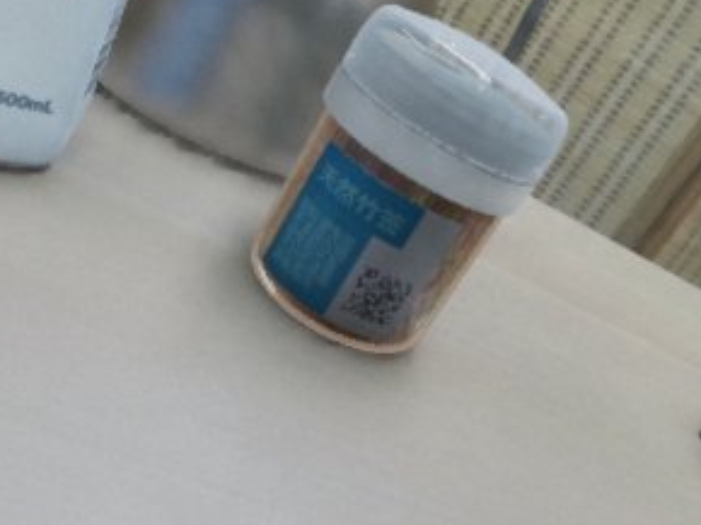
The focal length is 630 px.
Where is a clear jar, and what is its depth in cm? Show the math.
Position in the image: (378, 267)
Opposite edges: (278, 193), (446, 297)
Span in the image = √((446 − 278)² + (297 − 193)²) = 198 px
True span ≈ 6.1 cm
Depth = focal length × true span ÷ span in the image = 630 × 6.1 ÷ 198 = 19.4 cm
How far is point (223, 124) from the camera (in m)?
0.245
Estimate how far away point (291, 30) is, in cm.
23.9
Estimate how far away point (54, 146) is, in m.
0.179
